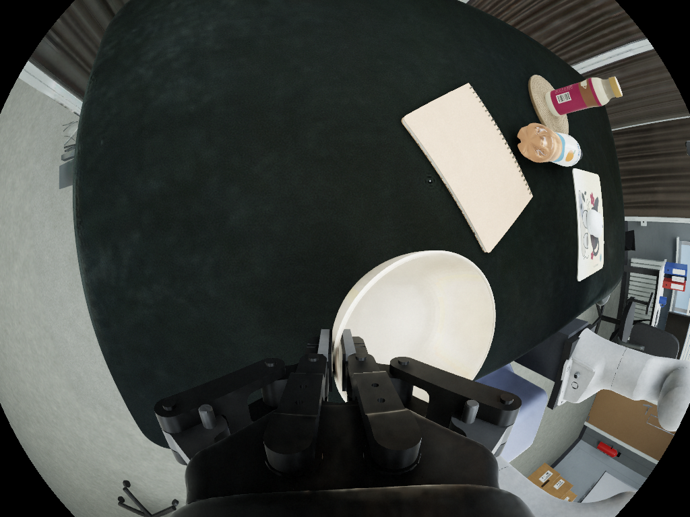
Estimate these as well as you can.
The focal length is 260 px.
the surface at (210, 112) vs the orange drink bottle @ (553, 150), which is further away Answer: The orange drink bottle @ (553, 150)
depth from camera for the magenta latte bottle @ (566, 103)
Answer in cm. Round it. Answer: Approx. 31 cm
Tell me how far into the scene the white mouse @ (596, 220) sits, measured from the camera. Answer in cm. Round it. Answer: Approx. 40 cm
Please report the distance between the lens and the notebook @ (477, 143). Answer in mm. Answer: Approx. 307 mm
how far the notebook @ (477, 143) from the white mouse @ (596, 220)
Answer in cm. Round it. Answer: Approx. 42 cm
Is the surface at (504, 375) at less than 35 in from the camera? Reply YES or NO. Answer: YES
